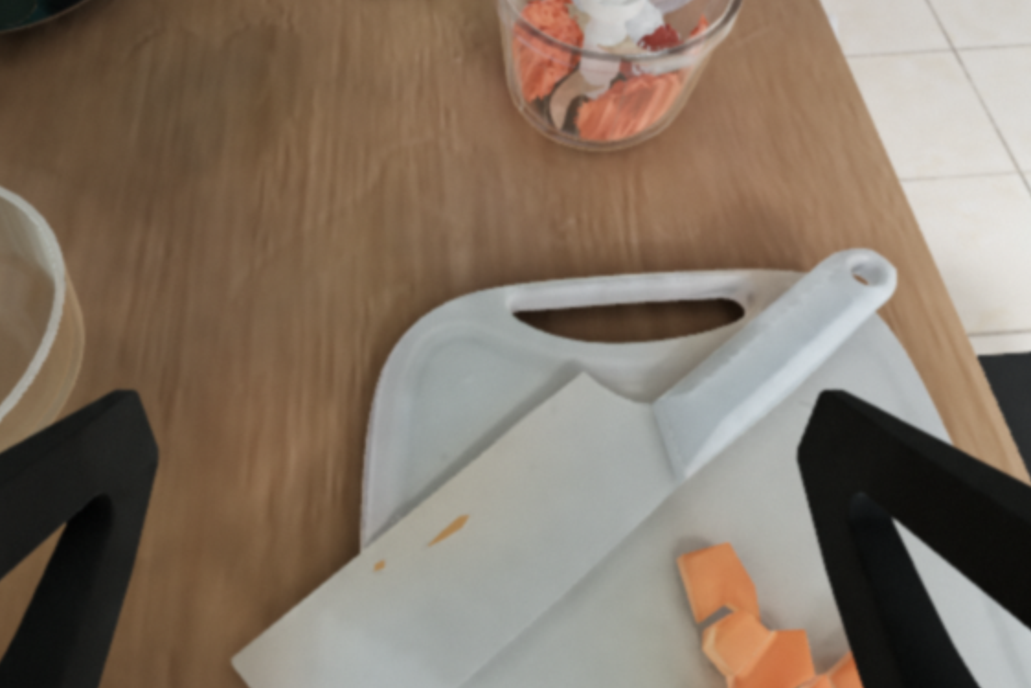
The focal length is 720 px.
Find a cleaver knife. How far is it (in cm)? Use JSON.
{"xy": [392, 631], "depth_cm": 21.8}
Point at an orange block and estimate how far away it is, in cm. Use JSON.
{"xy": [701, 576], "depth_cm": 22.2}
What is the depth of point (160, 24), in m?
0.378
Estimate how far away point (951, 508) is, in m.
0.076
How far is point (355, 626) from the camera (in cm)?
21.8
